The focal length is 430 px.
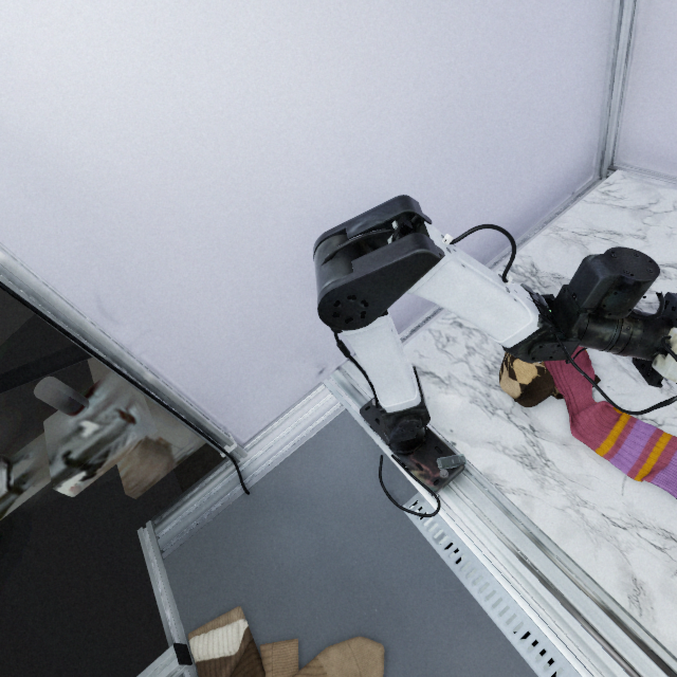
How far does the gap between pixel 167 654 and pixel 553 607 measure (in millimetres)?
538

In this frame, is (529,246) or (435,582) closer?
(435,582)

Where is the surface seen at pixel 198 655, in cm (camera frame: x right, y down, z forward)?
(-20.4, 46.2, 62.5)

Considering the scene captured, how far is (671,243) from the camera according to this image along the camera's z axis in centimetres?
78.3

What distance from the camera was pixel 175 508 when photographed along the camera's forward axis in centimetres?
81.7

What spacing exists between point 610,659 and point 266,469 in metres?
0.551

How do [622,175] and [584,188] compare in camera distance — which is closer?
[622,175]

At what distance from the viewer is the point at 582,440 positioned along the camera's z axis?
2.019 ft

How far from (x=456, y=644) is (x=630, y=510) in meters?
0.285

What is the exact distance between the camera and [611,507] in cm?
56.9

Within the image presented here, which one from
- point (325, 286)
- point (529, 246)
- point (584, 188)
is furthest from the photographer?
point (584, 188)

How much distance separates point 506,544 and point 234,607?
42.0 cm

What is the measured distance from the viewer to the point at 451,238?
0.412 metres

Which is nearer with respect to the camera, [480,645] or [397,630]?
[480,645]

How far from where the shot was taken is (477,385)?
74.4 centimetres

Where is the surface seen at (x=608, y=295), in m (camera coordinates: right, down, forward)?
(0.296, -0.047, 0.469)

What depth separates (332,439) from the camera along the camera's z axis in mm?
783

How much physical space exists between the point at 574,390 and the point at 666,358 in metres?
0.193

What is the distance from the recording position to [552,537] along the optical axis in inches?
22.49

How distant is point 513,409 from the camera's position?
0.696 m

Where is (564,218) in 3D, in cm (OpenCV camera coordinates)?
(48.0, -25.5, 91.0)

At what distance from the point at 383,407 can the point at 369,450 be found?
18.8 centimetres

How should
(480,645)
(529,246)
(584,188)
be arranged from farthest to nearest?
(584,188) > (529,246) > (480,645)
